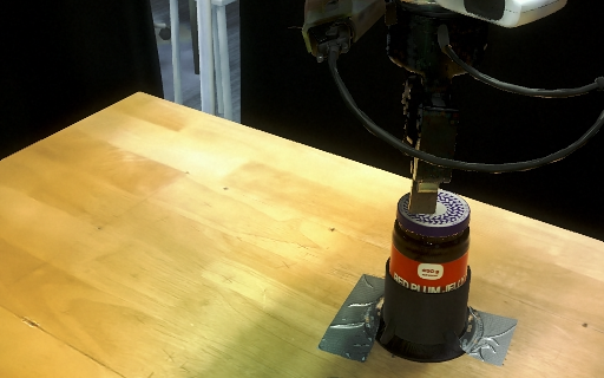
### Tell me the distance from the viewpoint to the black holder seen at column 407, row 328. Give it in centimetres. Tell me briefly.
About 74.6 centimetres from the camera.

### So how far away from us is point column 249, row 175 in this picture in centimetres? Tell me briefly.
103.1 centimetres from the camera.

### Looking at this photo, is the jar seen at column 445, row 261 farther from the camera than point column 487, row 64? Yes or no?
No.

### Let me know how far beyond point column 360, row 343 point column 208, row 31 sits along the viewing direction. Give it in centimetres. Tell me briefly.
by 80.0 centimetres

